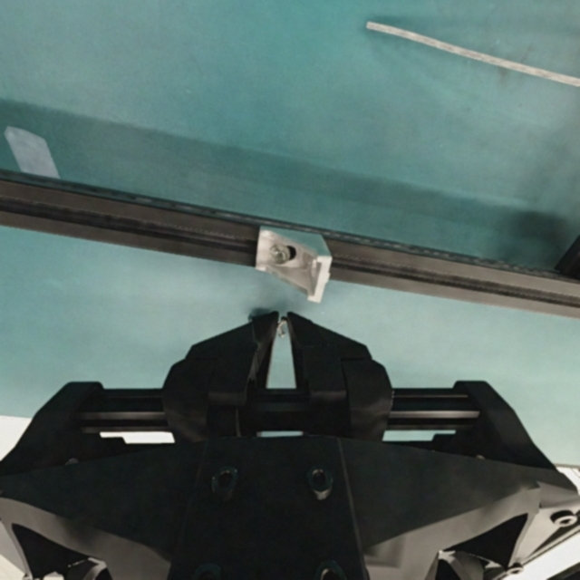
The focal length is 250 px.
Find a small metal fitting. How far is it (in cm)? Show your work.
Location: (307, 280)
Edges: (289, 285), (297, 231)
Size in the image = sqrt((297 - 289)^2 + (285 - 231)^2) = 55 px
Physical size: about 2.3 cm
Distance = focal length * physical size / size in the image = 250 * 2.3 / 55 = 10.5 cm
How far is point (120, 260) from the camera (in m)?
0.153
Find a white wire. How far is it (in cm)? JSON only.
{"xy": [375, 25], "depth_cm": 10.3}
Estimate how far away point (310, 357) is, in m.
0.089
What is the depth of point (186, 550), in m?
0.037
